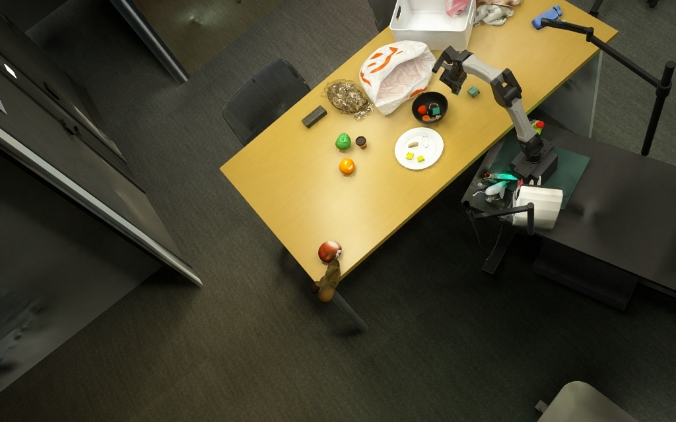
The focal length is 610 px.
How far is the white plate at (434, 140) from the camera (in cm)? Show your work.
Real span ≈ 22.4 cm
Edges: (397, 159), (440, 137)
Span in pixels = √((440 − 397)² + (159 − 137)²) = 48 px
Depth = focal length × real span ÷ span in pixels = 610 × 22.4 ÷ 48 = 284.7 cm
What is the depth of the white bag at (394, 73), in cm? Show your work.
Real span ≈ 37.3 cm
Edges: (365, 92), (430, 51)
Span in pixels = √((430 − 365)² + (92 − 51)²) = 77 px
Depth = focal length × real span ÷ span in pixels = 610 × 37.3 ÷ 77 = 295.5 cm
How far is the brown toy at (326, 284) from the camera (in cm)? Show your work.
Real span ≈ 15.2 cm
Edges: (317, 296), (339, 269)
Span in pixels = √((339 − 317)² + (296 − 269)²) = 35 px
Depth = focal length × real span ÷ span in pixels = 610 × 15.2 ÷ 35 = 264.9 cm
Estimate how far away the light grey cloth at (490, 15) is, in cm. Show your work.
Real span ≈ 18.0 cm
Edges: (474, 15), (511, 15)
Span in pixels = 511 − 474 = 37 px
Depth = focal length × real span ÷ span in pixels = 610 × 18.0 ÷ 37 = 296.8 cm
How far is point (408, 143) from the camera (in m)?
2.889
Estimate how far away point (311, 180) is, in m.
2.955
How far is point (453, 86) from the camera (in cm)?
271.5
